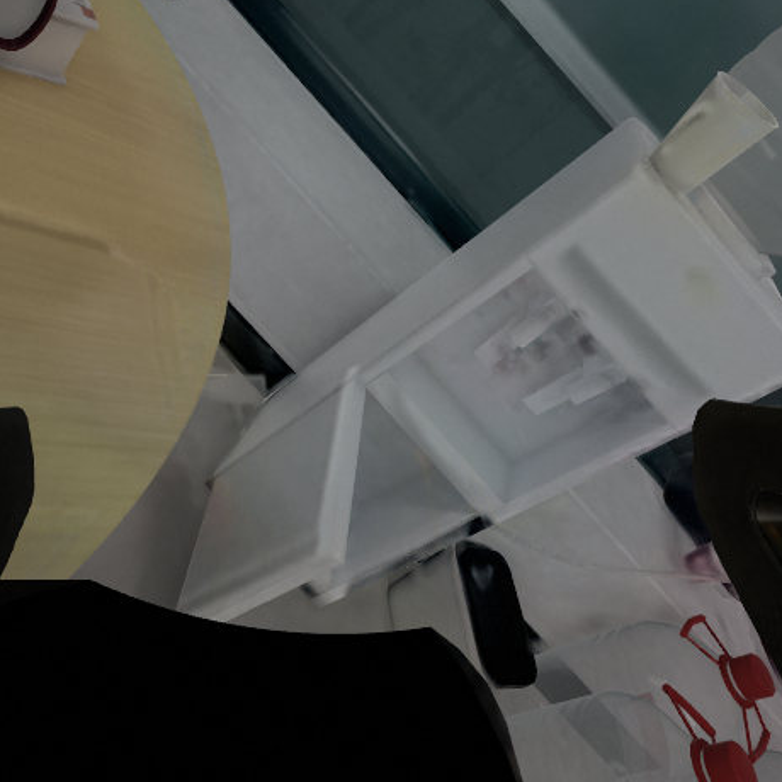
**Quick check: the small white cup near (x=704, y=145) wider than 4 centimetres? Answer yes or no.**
yes

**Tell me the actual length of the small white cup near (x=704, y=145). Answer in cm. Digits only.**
12.5

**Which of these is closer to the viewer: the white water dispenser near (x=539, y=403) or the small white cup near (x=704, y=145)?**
small white cup

